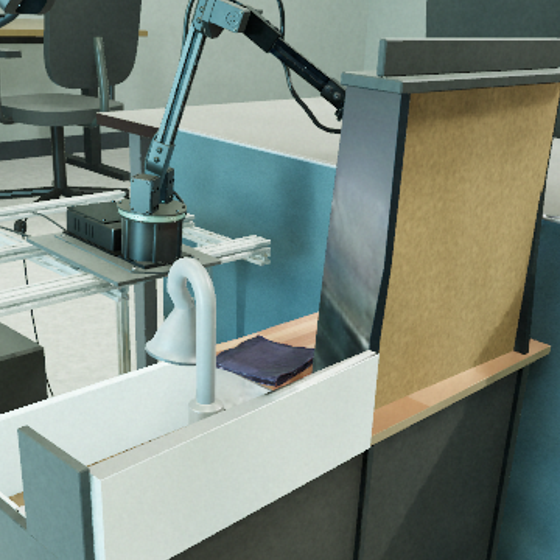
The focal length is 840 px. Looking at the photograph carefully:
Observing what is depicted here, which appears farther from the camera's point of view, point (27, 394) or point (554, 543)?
point (27, 394)

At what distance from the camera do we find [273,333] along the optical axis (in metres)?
1.155

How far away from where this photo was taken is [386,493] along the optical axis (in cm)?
95.9

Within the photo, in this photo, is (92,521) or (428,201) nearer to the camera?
(92,521)

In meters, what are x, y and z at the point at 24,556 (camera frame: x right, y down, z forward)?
(-0.224, 0.241, 0.728)

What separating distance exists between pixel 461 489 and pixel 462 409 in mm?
131

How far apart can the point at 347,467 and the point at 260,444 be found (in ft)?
0.560

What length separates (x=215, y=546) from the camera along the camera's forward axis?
764 mm

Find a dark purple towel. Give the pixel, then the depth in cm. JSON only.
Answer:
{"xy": [262, 357], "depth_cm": 106.1}

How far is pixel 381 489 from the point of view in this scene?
0.949 metres

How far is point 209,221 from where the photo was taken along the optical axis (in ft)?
5.389

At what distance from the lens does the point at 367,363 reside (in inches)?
33.25

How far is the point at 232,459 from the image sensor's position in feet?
2.388

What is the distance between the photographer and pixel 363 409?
2.824ft

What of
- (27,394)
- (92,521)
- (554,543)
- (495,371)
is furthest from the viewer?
(27,394)

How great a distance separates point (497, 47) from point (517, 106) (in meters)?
0.088

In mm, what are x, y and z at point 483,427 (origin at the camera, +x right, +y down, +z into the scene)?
(268, 194, 1090)

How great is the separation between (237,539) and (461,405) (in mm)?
374
